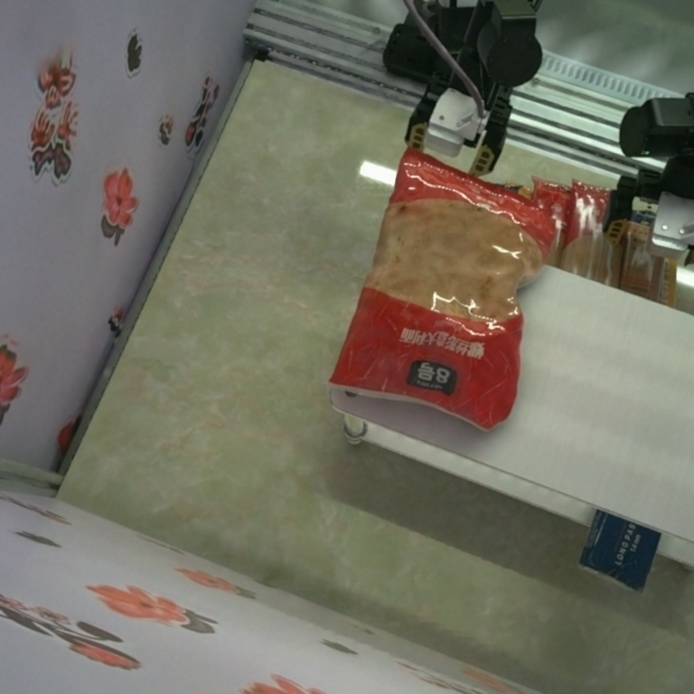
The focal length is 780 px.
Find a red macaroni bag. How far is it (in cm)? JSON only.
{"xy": [446, 257], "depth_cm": 69.4}
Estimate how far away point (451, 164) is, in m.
1.15
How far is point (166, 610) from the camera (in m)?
0.54
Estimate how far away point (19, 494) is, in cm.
90.2
